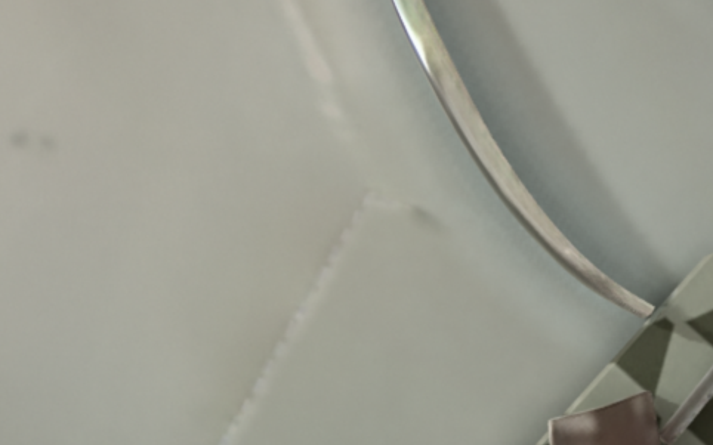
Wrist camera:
[request] The spot at pixel 681,444 closer than 3 inches to the lens? Answer yes or no.
[reply] No.
[request] I want to know how far the spot at pixel 653,411 is from the camera.
[reply] The spot at pixel 653,411 sits about 6.1 inches away.
[request] The spot at pixel 700,380 — depth?
[reply] The spot at pixel 700,380 sits about 6.2 inches away.
[request] Checking: how far is the spot at pixel 660,429 from my camera right now?
[reply] That's 6.2 inches.
[request] How far away from the viewer does the spot at pixel 632,416 sit?
[reply] Close to 6.1 inches.
[request] What's the distance to the spot at pixel 423,53 from the camera position?
[reply] About 6.3 inches.
